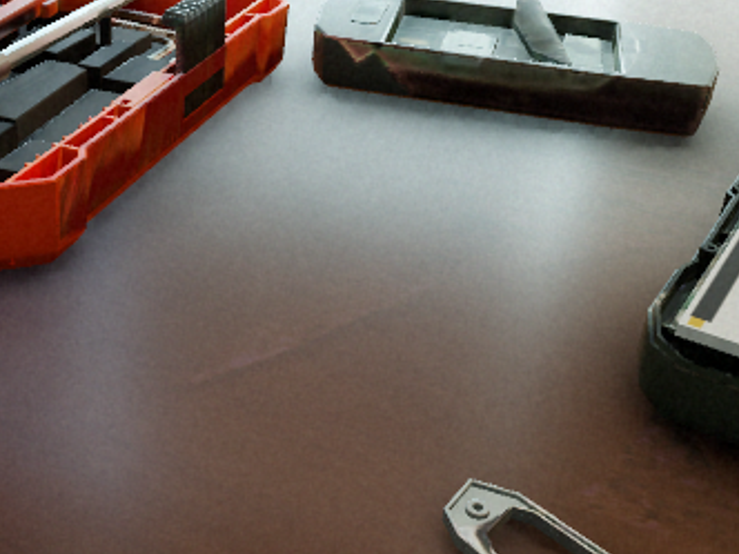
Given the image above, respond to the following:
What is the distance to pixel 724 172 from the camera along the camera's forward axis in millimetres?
298

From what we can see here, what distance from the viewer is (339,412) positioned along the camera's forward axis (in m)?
0.197

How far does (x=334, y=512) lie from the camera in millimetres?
176

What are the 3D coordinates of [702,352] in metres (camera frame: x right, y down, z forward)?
(0.056, 0.013, 0.201)

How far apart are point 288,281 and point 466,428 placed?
5.4cm

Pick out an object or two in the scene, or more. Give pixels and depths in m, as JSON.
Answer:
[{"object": "grey-green hollow casing", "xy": [392, 56], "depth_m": 0.312}]

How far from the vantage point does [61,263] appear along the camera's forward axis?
23.0cm

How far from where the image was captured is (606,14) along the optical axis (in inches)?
15.75

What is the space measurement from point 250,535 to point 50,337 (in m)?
0.062

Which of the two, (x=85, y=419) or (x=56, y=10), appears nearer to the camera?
(x=85, y=419)

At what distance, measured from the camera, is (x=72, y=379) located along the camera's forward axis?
197mm

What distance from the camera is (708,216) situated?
27.6 cm

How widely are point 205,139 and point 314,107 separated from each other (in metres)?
0.036

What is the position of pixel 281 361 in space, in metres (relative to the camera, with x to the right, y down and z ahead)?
(-0.016, 0.015, 0.209)

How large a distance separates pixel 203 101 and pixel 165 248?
5.7 cm

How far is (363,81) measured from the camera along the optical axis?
1.039 ft
